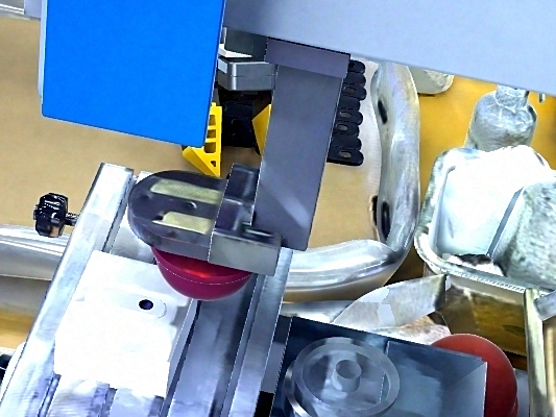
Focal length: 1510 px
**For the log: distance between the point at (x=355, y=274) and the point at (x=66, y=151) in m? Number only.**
0.28

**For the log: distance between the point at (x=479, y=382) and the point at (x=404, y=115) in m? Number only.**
0.50

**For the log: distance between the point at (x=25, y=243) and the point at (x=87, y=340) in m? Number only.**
0.33

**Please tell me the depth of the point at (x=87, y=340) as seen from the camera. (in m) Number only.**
0.89

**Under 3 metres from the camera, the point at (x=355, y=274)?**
Yes.

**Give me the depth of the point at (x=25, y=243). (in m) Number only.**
1.20

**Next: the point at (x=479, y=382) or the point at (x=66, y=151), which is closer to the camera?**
point at (x=479, y=382)

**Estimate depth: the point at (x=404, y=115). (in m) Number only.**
1.40

